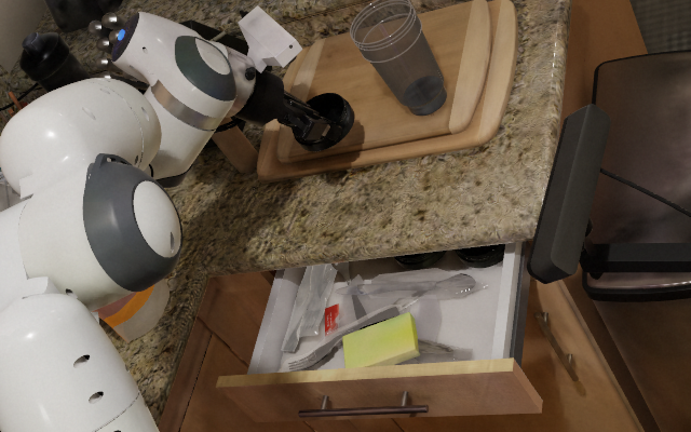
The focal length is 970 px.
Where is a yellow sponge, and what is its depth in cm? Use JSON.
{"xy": [402, 343], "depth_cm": 140.2}
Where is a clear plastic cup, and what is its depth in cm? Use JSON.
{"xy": [424, 91], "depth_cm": 143.7}
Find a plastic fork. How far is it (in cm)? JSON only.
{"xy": [314, 358], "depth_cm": 147.3}
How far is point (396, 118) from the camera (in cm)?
151.4
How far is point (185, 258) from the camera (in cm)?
159.7
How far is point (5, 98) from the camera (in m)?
2.051
